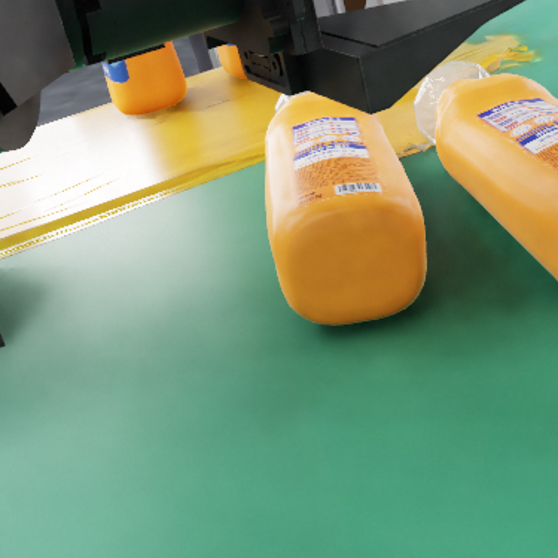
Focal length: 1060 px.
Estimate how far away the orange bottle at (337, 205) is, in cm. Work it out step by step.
Physical span ≈ 8.1 cm
Edge pixels: (266, 218), (415, 193)
Span in pixels = √((415 − 266)² + (218 − 193)²) = 151 px
Depth = focal length × physical span ÷ span in pixels = 1060 × 8.1 ÷ 151 = 56.9 cm
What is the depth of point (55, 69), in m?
0.290
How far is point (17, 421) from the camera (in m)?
0.549
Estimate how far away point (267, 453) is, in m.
0.479
